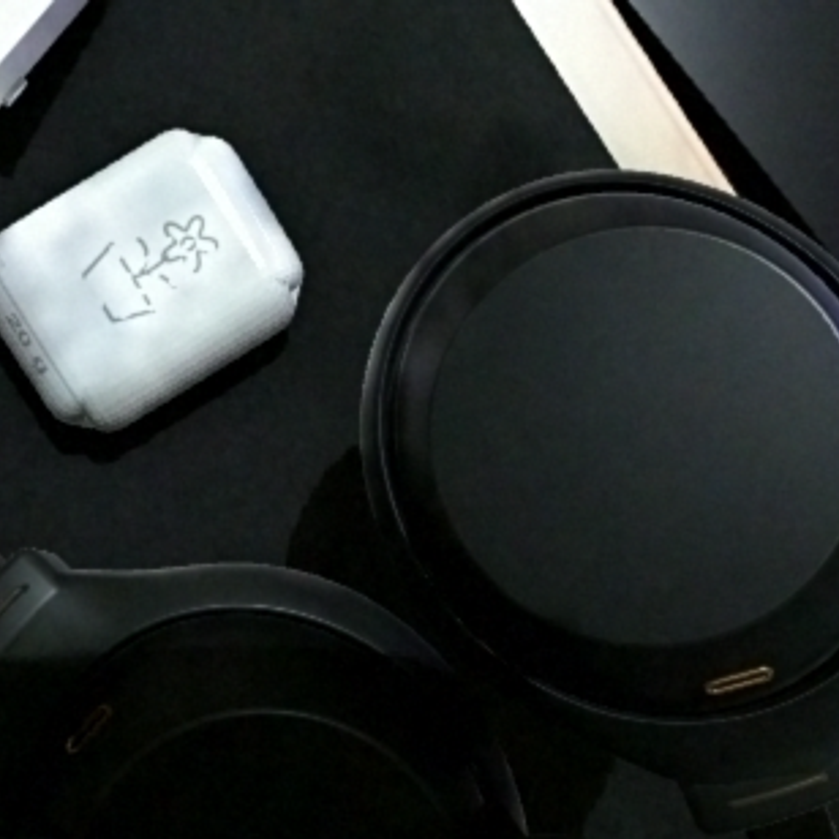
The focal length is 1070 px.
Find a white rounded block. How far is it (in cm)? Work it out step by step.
Pixel: (107, 287)
Edges: (16, 358), (266, 204)
Apparent size = √((266 - 16)² + (358 - 204)²) = 294 px
Physical size ≈ 6.4 cm
Distance = focal length × physical size / apparent size = 1070 × 6.4 / 294 = 23.3 cm
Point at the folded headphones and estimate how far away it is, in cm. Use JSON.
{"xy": [687, 510], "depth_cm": 13.9}
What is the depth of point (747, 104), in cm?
28.6
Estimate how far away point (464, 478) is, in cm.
14.8
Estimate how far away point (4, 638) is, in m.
0.159
